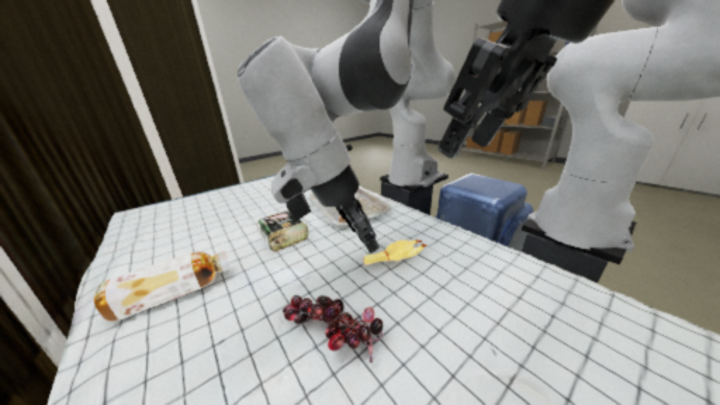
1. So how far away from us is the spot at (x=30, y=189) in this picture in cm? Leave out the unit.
59.3
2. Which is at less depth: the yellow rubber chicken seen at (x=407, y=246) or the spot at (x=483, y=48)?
spot at (x=483, y=48)
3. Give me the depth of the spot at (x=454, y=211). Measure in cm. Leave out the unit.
76.8
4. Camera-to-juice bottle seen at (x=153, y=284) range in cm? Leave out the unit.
38.8
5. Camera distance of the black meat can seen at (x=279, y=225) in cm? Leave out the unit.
54.8
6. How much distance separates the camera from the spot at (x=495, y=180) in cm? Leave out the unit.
80.1
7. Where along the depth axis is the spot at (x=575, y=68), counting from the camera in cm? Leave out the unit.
42.4
